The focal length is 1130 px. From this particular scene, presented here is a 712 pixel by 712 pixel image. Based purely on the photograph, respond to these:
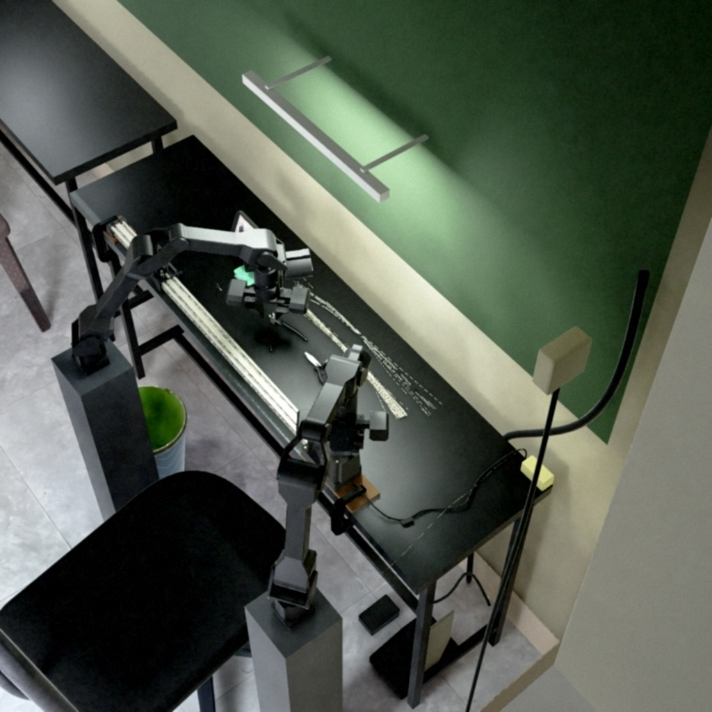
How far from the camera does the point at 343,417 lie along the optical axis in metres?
2.22

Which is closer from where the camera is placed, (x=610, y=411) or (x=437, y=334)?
(x=610, y=411)

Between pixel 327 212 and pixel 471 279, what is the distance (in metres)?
0.55

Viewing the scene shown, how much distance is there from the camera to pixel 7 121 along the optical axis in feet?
10.40

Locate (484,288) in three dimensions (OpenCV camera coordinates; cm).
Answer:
(27.0, -14.0, 235.6)

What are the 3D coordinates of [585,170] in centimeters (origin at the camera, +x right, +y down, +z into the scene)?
(38.8, -31.4, 190.4)

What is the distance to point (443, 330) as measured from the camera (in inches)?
102.18

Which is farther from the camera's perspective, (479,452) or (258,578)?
(258,578)

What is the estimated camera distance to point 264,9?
2.54 metres

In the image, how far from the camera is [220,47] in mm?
2816

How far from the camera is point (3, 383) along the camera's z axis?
11.785 ft

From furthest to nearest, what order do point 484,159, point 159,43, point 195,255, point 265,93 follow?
point 159,43
point 195,255
point 265,93
point 484,159

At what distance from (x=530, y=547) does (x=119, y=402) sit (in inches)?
41.77

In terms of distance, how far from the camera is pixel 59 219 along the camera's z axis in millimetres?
4056

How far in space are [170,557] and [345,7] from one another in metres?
1.33

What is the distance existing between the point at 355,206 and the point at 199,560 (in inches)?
36.25

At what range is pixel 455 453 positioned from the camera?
2484 mm
